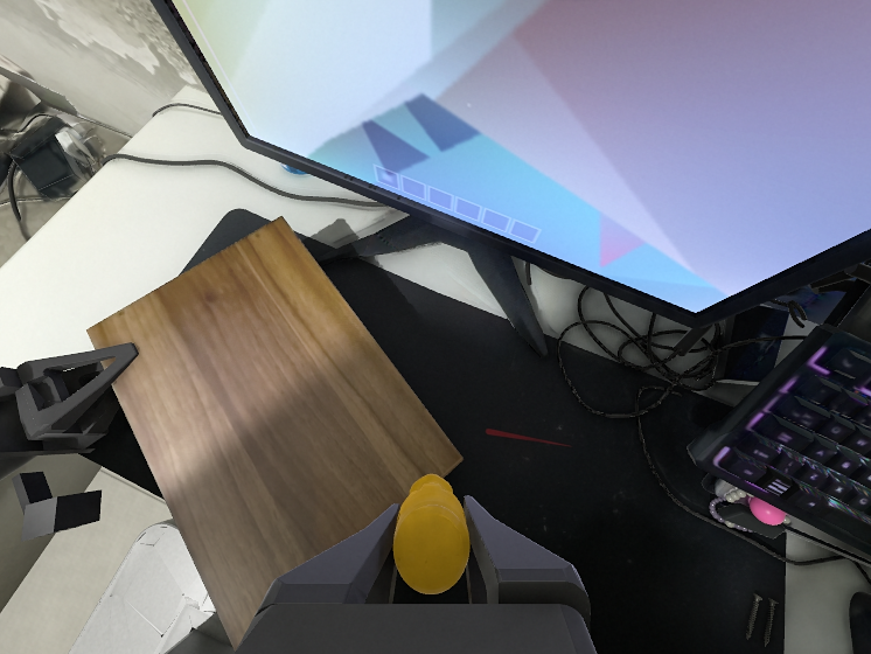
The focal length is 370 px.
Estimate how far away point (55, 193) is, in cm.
71.3
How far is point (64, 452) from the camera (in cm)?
33.5
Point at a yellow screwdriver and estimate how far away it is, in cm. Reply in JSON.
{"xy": [431, 508], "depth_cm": 11.8}
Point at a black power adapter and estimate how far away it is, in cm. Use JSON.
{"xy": [37, 160], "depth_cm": 71.7}
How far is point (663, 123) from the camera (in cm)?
21.2
